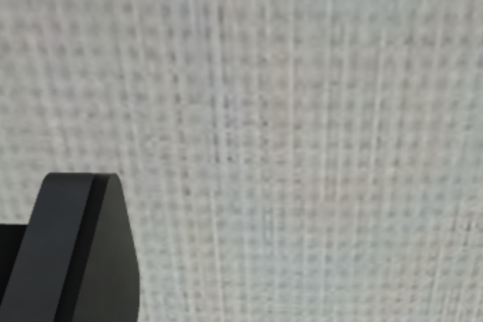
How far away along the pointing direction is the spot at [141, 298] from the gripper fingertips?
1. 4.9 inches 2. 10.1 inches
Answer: 2.
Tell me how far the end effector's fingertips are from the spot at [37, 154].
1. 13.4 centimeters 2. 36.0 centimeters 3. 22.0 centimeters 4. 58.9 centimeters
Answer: 2.
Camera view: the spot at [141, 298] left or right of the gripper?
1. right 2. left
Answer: 2.
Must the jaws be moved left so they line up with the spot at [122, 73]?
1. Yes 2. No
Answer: 1.
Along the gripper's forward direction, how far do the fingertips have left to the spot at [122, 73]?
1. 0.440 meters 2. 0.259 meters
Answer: 2.
